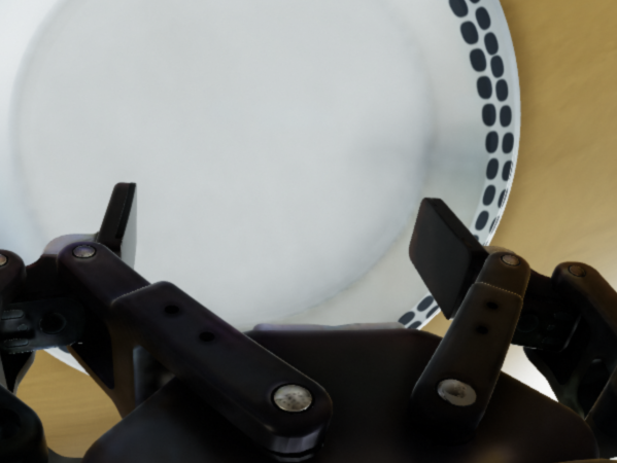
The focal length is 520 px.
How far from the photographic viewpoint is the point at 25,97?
0.18m

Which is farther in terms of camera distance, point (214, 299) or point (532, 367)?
point (532, 367)

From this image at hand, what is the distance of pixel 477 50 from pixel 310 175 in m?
0.09

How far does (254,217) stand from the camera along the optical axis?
22.9 cm

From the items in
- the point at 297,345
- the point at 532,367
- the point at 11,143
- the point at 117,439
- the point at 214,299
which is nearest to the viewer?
the point at 117,439

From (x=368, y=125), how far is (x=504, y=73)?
0.06 m

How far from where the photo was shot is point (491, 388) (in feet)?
0.26

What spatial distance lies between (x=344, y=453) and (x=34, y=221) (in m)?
0.19

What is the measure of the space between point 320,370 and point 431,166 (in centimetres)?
16.4

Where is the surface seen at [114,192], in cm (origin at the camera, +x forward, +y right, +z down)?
(13.2, -5.2, -1.0)

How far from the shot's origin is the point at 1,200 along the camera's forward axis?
196 millimetres

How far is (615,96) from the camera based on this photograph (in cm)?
24.0

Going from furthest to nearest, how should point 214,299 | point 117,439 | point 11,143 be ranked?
point 214,299 → point 11,143 → point 117,439

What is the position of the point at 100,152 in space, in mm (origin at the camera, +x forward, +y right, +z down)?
(202, -86, -31)

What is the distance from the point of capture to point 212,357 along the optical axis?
0.251ft

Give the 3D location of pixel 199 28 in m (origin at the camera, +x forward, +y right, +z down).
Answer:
(0.185, -0.041, -0.078)

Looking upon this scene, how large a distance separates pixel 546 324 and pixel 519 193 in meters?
0.14

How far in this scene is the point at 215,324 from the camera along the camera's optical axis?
0.08 m

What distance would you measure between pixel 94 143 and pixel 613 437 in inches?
7.94

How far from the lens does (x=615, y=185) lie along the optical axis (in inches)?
10.54

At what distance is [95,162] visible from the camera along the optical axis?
0.20m

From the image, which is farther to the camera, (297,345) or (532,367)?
(532,367)
